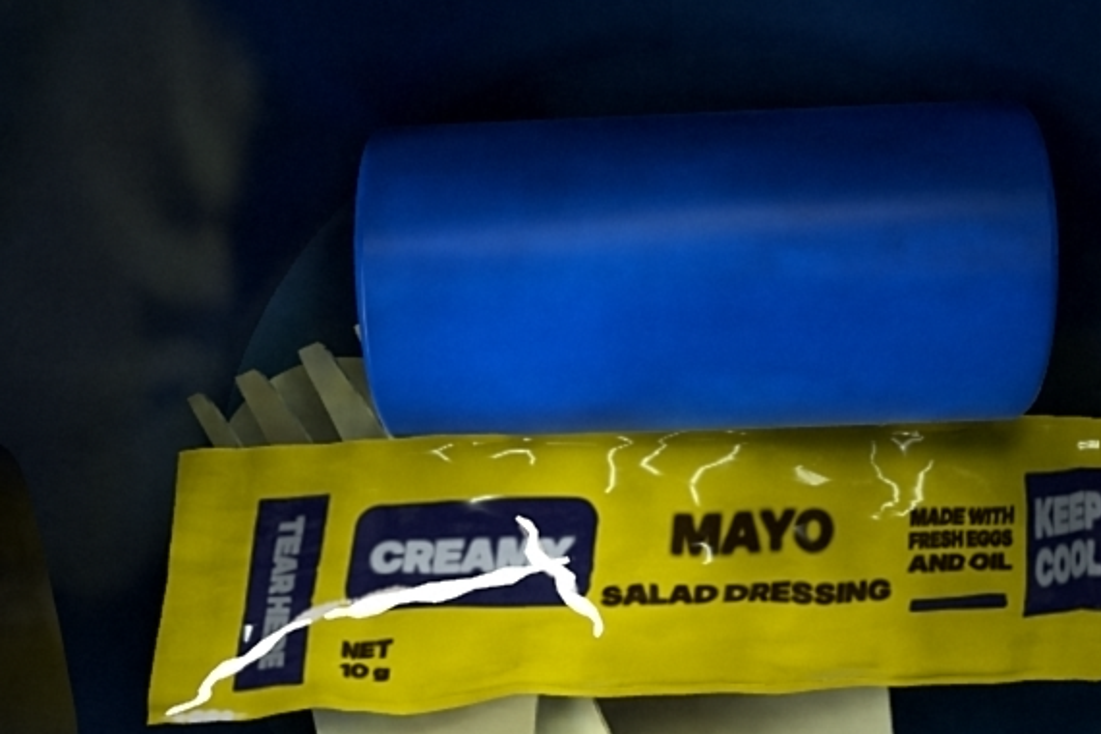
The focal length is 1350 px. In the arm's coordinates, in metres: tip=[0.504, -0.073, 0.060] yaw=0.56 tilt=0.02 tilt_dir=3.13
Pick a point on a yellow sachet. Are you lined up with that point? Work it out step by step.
Yellow sachet: pixel (860, 536)
Spot straight below the gripper: (675, 333)
Offset right in the picture ≈ 0.018 m
Offset up in the picture ≈ -0.023 m
Picture right, in the arm's axes = (cos(yaw), sin(yaw)) = (cos(0.56), sin(0.56)) = (0.847, 0.531)
Picture up, in the arm's axes = (-sin(yaw), cos(yaw)) = (-0.531, 0.847)
Move = offset right × picture right + offset up × picture up = 0.018 × (0.847, 0.531) + (-0.023) × (-0.531, 0.847) = (0.027, -0.010) m
Target = tip + move = (0.504, -0.073) + (0.027, -0.010) = (0.531, -0.083) m
Length of the move = √(0.027² + (-0.010)²) = 0.029 m
Lined up (within 0.02 m)? 0.029 ≥ 0.02, so no
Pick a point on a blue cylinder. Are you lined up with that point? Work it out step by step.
Blue cylinder: pixel (835, 281)
Spot straight below the gripper: (675, 333)
Offset right in the picture ≈ 0.013 m
Offset up in the picture ≈ 0.005 m
Picture right, in the arm's axes = (cos(yaw), sin(yaw)) = (cos(0.56), sin(0.56)) = (0.847, 0.531)
Picture up, in the arm's axes = (-sin(yaw), cos(yaw)) = (-0.531, 0.847)
Move = offset right × picture right + offset up × picture up = 0.013 × (0.847, 0.531) + 0.005 × (-0.531, 0.847) = (0.008, 0.011) m
Target = tip + move = (0.504, -0.073) + (0.008, 0.011) = (0.512, -0.062) m
Length of the move = √(0.008² + 0.011²) = 0.014 m
Lined up (within 0.02 m)? 0.014 < 0.02, so yes
